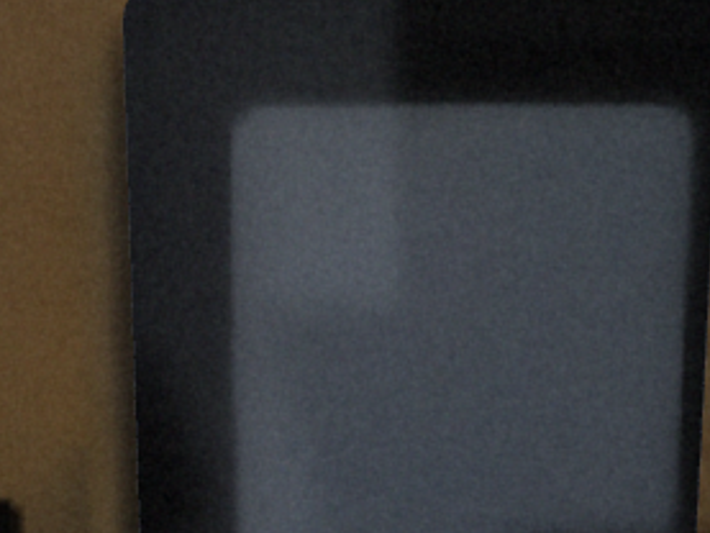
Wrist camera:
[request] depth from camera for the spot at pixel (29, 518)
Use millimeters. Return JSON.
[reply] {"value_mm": 110}
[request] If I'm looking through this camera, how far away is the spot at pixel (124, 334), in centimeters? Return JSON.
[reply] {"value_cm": 10.8}
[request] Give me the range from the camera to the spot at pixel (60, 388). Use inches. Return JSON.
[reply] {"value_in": 4.3}
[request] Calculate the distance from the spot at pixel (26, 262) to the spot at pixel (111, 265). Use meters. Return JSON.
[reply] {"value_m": 0.007}
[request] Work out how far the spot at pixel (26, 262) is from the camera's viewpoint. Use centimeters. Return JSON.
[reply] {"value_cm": 10.7}
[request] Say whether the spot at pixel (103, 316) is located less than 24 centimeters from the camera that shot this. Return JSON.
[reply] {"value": true}
